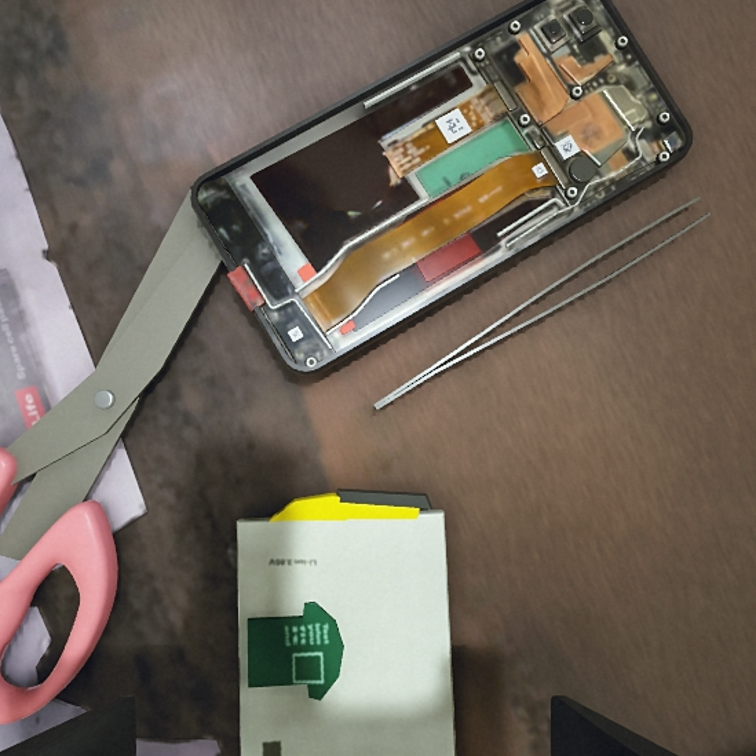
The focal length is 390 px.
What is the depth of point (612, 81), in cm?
13.3
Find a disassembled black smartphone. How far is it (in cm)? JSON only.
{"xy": [427, 210], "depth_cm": 12.8}
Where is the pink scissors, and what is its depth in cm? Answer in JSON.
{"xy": [62, 470], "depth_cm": 13.1}
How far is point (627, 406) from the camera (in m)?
0.138
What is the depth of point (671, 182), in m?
0.140
